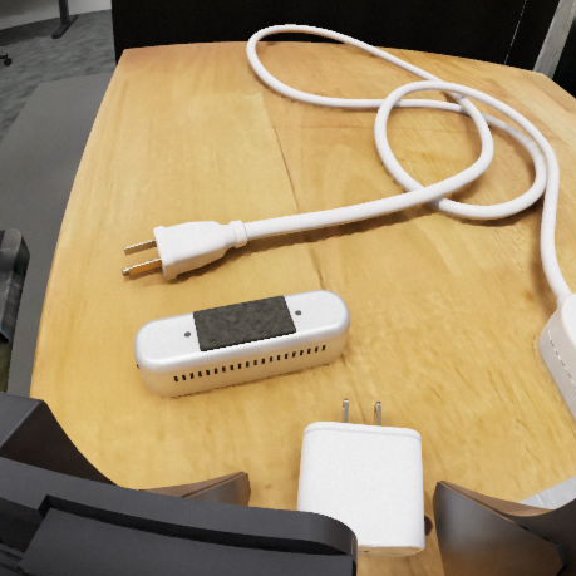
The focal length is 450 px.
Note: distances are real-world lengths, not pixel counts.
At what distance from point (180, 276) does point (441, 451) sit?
0.149 meters

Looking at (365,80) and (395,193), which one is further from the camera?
(365,80)

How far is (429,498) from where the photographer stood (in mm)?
154

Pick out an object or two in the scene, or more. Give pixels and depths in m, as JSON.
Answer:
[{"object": "white power cord", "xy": [181, 239], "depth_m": 0.212}, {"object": "white rounded bar", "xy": [170, 350], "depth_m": 0.164}, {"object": "white charger", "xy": [340, 472], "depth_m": 0.135}]

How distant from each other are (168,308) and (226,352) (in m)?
0.057

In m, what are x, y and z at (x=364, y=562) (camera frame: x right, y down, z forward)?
(0.026, 0.099, 0.137)

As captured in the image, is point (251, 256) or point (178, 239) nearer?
point (178, 239)

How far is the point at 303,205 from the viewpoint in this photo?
0.878ft

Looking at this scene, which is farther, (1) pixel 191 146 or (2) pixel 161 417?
(1) pixel 191 146

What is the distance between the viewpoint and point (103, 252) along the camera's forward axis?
231 mm

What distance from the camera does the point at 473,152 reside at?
1.105 ft

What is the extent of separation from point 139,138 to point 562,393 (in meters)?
0.321

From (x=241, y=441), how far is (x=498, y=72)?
0.578 meters

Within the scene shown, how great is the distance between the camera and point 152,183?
274mm

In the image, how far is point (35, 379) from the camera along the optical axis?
6.97 inches

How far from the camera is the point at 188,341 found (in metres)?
0.167

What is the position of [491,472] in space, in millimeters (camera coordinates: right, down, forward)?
(84, 77, 161)

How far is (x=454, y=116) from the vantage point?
1.255 feet
